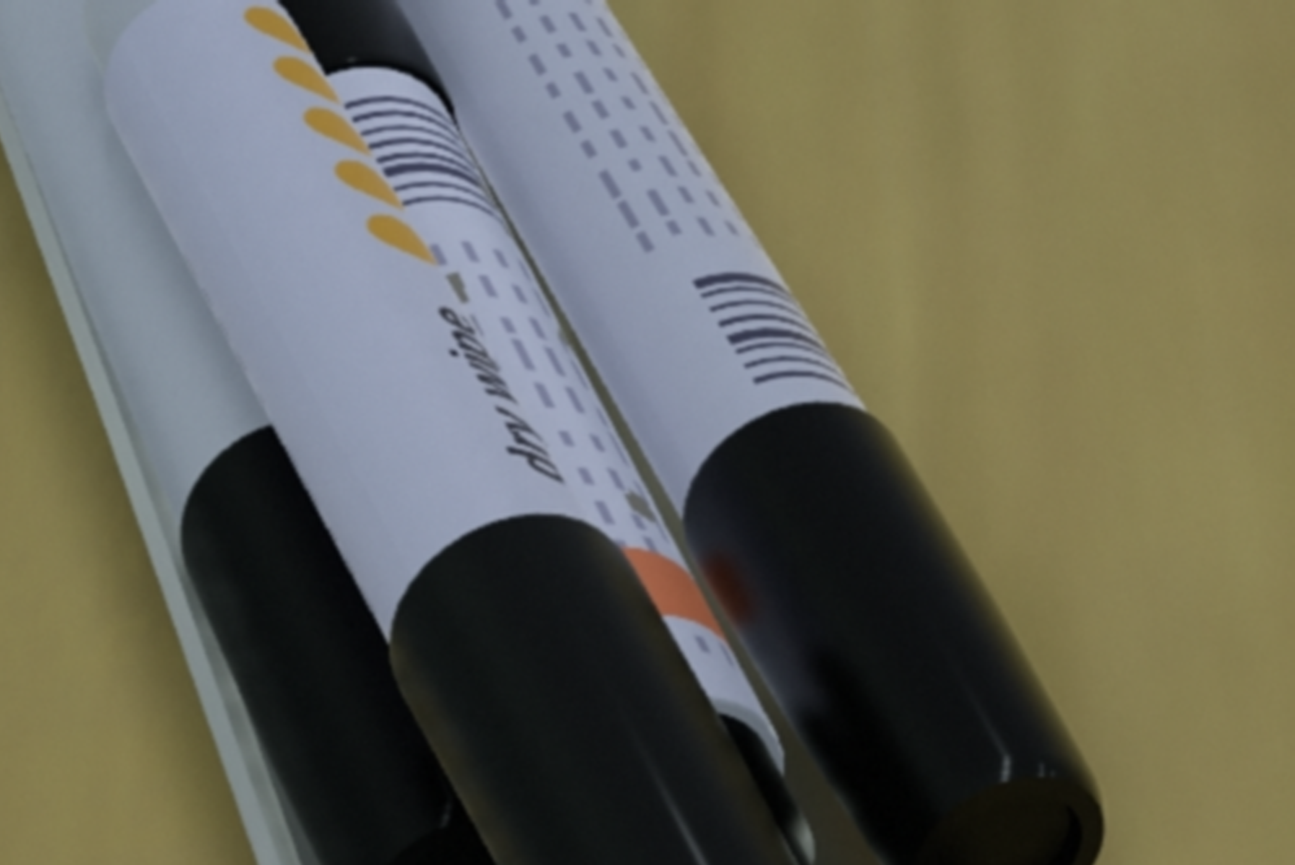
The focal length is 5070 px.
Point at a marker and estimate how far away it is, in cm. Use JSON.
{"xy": [317, 235], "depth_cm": 37.7}
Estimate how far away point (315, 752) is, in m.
0.36
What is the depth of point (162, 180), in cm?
39.4
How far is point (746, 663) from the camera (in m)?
0.38
